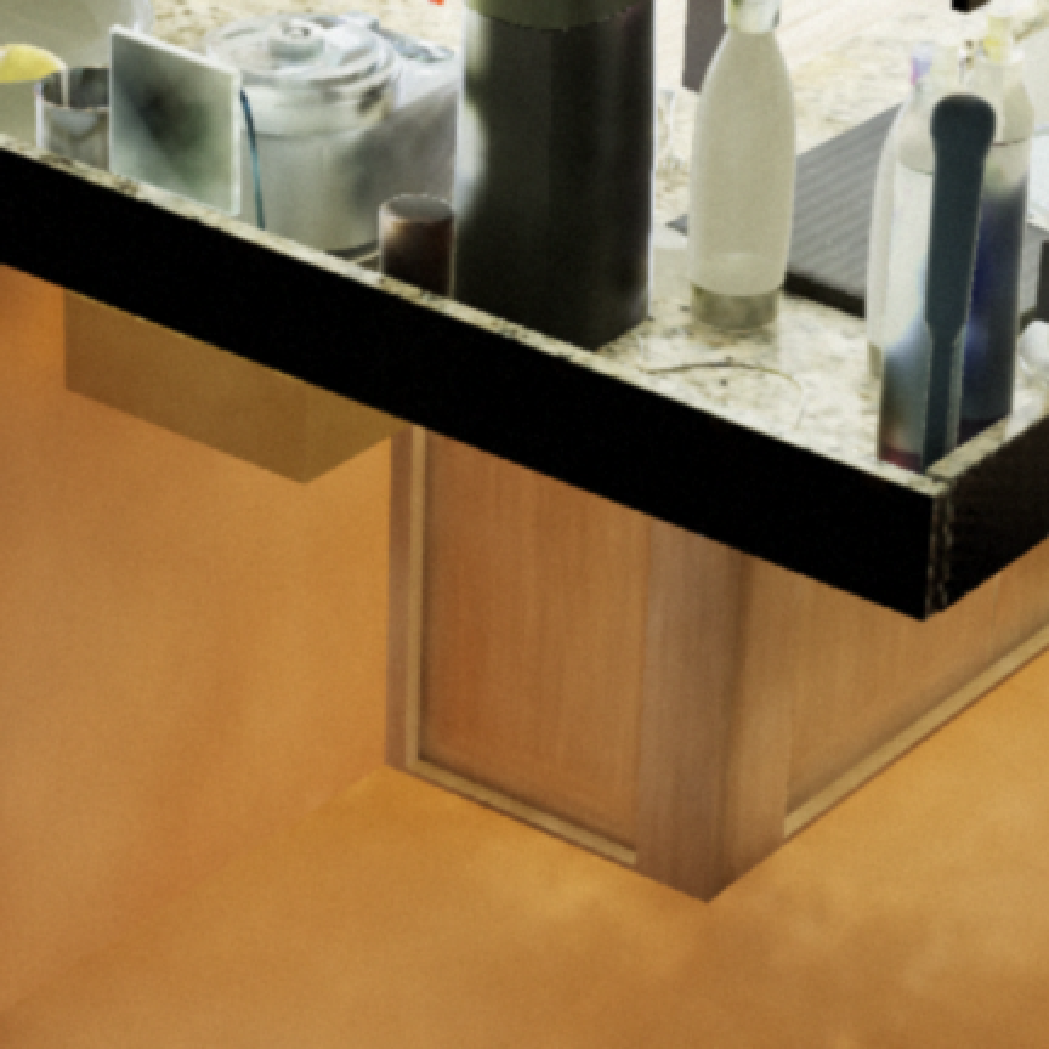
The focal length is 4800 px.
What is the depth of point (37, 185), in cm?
380.7
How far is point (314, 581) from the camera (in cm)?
452.6
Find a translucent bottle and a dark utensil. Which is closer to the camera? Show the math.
Translucent bottle: at (749, 297), depth ≈ 382.8 cm
Dark utensil: at (957, 156), depth ≈ 336.0 cm
Comparison: 336.0 < 382.8
Closer: dark utensil
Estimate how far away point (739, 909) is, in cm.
455.2
